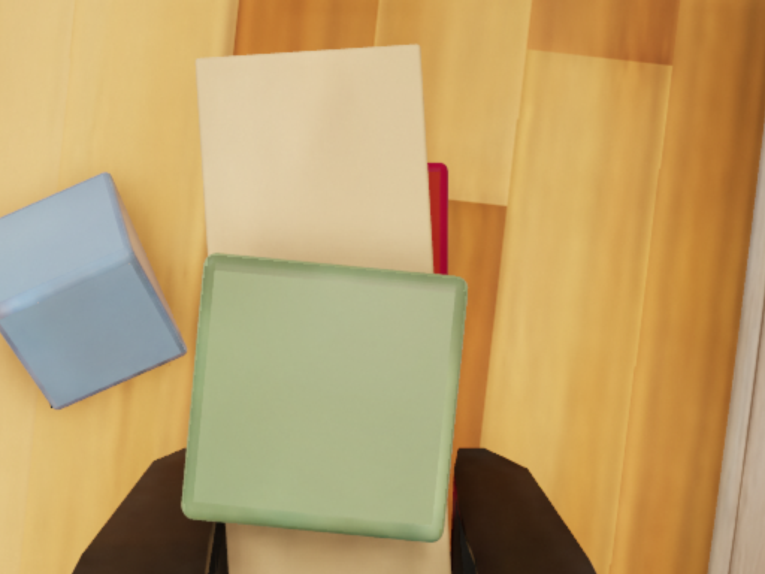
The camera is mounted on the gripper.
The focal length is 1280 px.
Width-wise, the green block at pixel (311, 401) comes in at 28 mm.
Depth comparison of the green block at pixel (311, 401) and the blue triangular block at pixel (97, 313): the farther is the blue triangular block.
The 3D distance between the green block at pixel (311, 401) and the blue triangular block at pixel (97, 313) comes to 117 mm.
